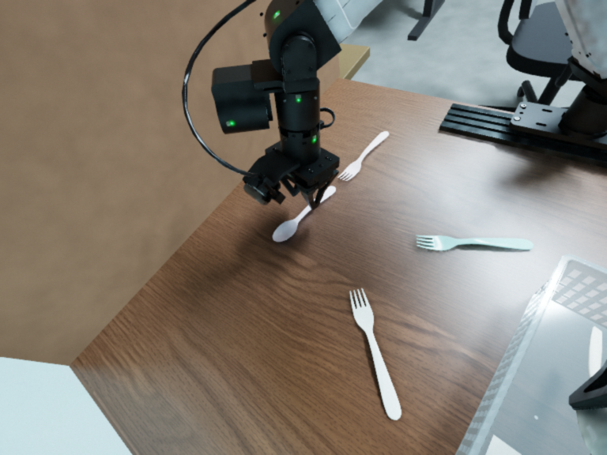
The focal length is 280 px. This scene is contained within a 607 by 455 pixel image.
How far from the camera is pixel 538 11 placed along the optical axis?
3.896ft

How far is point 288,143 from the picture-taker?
0.376 m

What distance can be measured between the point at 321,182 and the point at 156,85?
0.866 ft

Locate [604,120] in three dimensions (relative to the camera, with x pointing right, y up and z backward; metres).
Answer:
(0.457, 0.163, -0.424)

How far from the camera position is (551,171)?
1.564ft

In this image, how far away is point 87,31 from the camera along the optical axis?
0.305 m

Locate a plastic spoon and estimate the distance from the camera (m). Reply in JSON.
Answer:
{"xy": [287, 228], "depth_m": 0.510}

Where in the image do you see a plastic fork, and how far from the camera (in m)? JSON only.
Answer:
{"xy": [352, 168], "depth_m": 0.559}

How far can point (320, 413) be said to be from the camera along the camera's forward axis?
35.4 cm

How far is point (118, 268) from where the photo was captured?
0.451m

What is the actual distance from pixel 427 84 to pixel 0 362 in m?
2.179

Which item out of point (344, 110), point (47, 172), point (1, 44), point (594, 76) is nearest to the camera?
point (1, 44)

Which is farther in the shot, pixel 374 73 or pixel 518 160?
pixel 374 73

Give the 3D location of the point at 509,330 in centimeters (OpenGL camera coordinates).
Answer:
(26.9, -13.5, -36.4)

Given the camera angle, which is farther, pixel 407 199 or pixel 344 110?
pixel 344 110

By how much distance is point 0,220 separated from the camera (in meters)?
0.310

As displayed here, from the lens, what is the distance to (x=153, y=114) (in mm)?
397

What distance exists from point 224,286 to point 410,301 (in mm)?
299

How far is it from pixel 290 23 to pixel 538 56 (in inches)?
49.51
